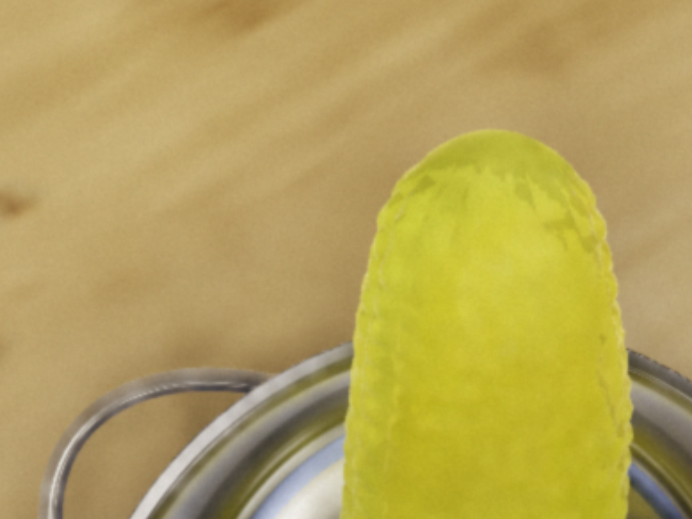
Measured from the camera, the farther of the point at [584, 148] and the point at [493, 480] is the point at [584, 148].
The distance separating the point at [493, 480] and the point at [525, 413] is roughly 0.010 meters.
Of the yellow corn cob at [491, 335] and the point at [683, 169], the camera is closer to the yellow corn cob at [491, 335].
In this image, the depth of the point at [529, 418] is roughly 0.170 meters.
From the viewpoint of this photo, the point at [34, 237] is 0.270 meters away.
As the crow flies, the point at [584, 148] to the yellow corn cob at [491, 335] is 0.108 meters.
